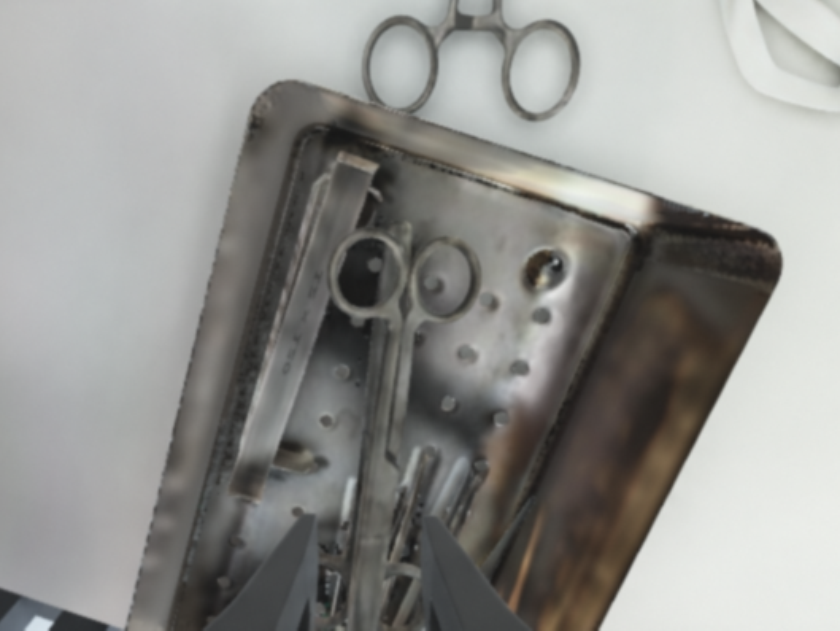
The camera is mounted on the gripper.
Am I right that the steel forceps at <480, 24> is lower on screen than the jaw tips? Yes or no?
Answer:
No.
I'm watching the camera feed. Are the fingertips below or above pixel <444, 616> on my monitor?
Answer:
Above.
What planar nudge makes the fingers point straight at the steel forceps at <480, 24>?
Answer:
Right 33 millimeters, up 108 millimeters.
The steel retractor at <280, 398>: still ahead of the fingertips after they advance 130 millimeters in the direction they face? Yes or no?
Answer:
No.
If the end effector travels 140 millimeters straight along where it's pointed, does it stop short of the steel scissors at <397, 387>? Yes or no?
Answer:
No.
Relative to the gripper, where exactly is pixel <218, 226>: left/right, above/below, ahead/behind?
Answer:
Left 52 millimeters, up 47 millimeters, forward 89 millimeters.
